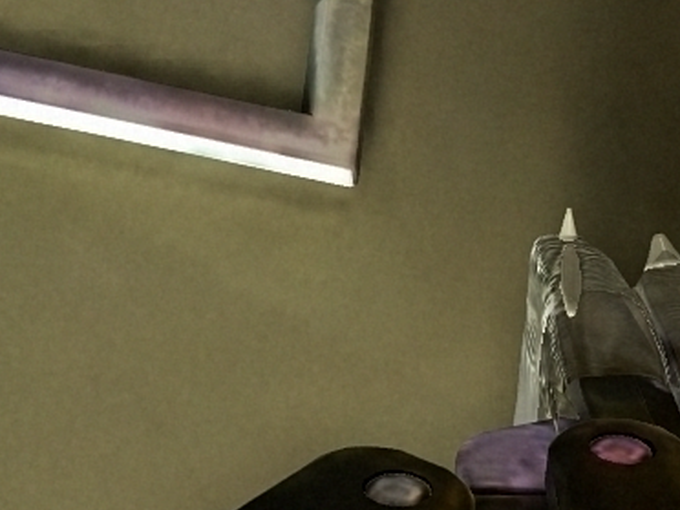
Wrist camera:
From the lens, point <238, 24> is about 18.3 cm away.
Of point <627, 454> and point <512, 371>, the one with the larger depth is point <512, 371>.
Along the camera's viewing axis, point <211, 68> is 18.0 cm out.
A straight line from point <238, 24> to point <627, 454> would be 8.1 cm long.
